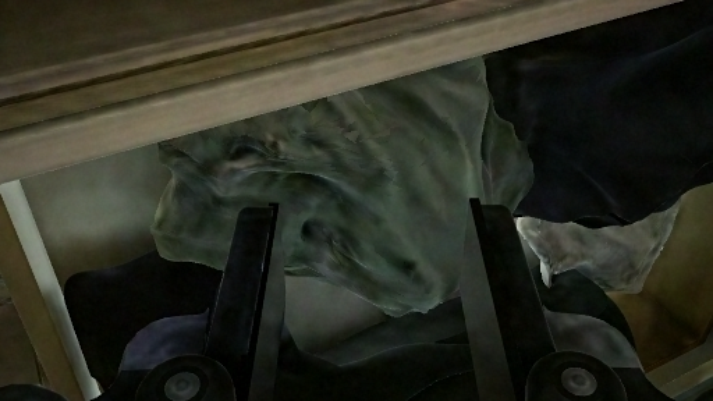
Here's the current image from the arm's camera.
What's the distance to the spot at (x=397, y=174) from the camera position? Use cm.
36.5 centimetres
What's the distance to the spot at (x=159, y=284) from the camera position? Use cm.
45.6 centimetres
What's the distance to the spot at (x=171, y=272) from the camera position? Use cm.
46.2 centimetres
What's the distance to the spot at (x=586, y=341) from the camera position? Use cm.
10.2 centimetres
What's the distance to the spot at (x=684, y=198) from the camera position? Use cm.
71.0 centimetres
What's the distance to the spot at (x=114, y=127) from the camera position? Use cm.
24.9 centimetres
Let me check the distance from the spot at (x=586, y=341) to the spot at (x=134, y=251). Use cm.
44.1 centimetres
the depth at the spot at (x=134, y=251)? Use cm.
50.0 centimetres
